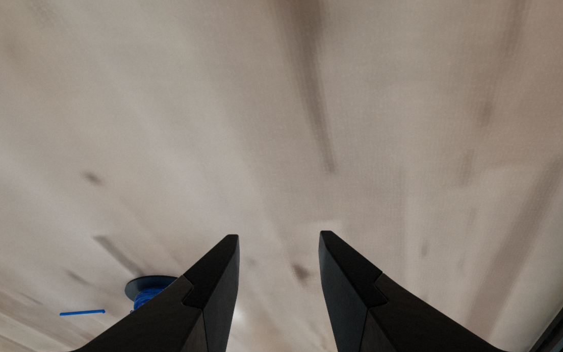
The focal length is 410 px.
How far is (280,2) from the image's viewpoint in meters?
0.15

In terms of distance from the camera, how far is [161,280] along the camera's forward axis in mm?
326

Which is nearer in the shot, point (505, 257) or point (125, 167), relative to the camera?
point (125, 167)

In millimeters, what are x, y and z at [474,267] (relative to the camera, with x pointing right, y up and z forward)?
(147, -70, 313)

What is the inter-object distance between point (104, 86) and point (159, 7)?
49mm

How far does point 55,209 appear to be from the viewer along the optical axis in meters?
0.25

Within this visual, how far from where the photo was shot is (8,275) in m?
0.32

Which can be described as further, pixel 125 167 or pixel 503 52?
pixel 125 167

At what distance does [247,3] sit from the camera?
0.15 m

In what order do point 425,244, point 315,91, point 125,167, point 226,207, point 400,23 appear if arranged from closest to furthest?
point 400,23
point 315,91
point 125,167
point 226,207
point 425,244

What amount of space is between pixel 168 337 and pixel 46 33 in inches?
5.59

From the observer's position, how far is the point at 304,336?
0.43 meters

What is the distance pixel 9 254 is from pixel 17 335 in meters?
0.20

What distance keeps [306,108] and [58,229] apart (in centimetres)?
19.4

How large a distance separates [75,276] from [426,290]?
29.2cm

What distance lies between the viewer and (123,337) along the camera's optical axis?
0.256 feet

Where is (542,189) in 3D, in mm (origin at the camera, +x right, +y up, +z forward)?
(151, -8, 241)

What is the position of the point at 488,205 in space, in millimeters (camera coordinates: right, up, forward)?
(127, -18, 253)

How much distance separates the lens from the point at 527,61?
175 mm

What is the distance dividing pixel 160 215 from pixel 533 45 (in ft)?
0.71

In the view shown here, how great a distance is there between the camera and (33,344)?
0.46 metres

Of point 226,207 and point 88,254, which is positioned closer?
point 226,207

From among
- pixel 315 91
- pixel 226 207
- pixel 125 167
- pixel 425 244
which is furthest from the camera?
pixel 425 244
